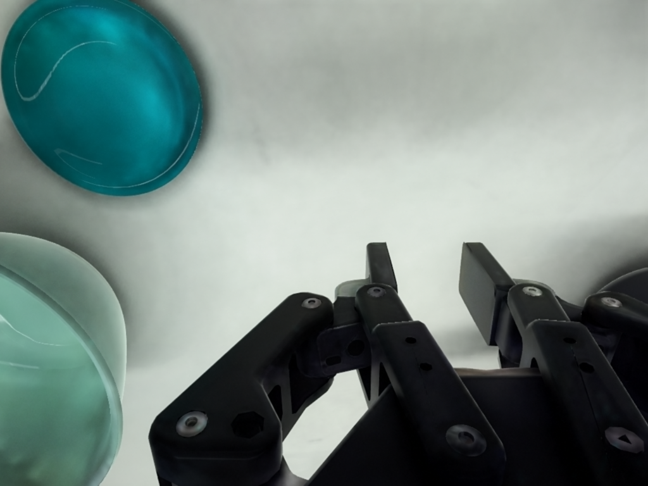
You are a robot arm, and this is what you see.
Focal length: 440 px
**Question:** How long would a straight line from the teal plate at pixel (73,81) to the spot at pixel (30,425) be?
**Answer:** About 206mm.

**Question:** Tell me how far into the scene the teal plate at pixel (73,81) sits, measured from the camera.
**Answer:** About 228mm.

**Question:** How far is the spot at pixel (470,163) away from the spot at pixel (81,162)?
**Answer:** About 212mm.

**Question:** How much distance separates the camera from the spot at pixel (81,162)?
**Answer:** About 239mm.

**Question:** What distance separates the spot at pixel (326,216) from the camera?
**Answer:** About 258mm.

